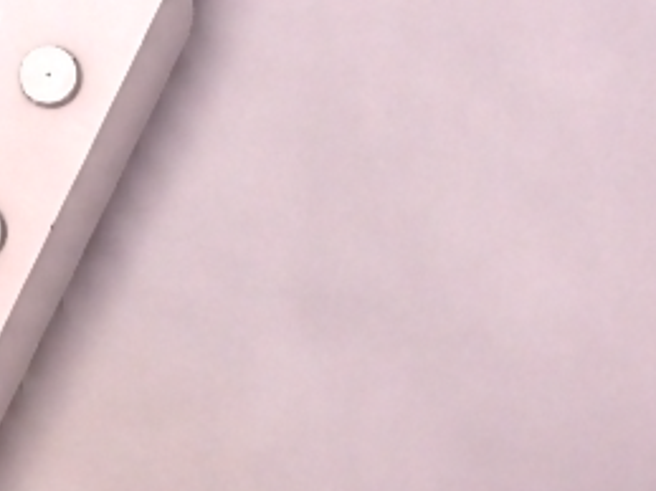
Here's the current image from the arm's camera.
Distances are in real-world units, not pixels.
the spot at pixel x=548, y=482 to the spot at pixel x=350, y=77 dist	12.5 cm
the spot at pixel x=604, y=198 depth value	24.8 cm
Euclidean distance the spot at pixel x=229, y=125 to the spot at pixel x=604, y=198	10.6 cm
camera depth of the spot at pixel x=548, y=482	23.9 cm
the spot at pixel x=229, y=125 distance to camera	24.7 cm
